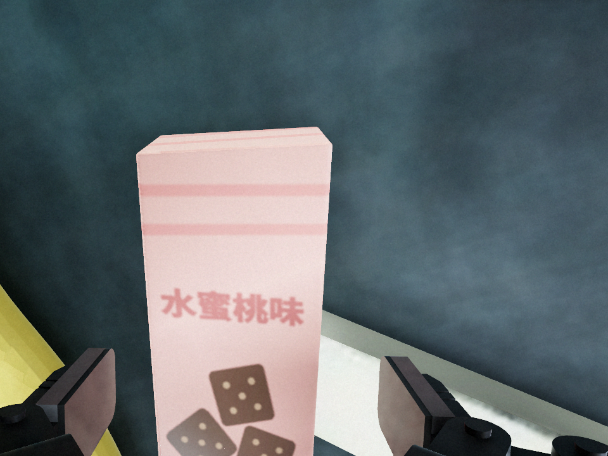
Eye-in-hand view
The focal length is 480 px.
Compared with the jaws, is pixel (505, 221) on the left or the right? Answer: Right.
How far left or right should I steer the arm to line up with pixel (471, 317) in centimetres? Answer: Right by 8.7cm.
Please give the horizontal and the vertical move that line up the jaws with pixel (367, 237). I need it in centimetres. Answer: Right by 4.6cm, up by 3.7cm.
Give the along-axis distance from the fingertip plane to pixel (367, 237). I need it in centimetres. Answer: 4.7cm.
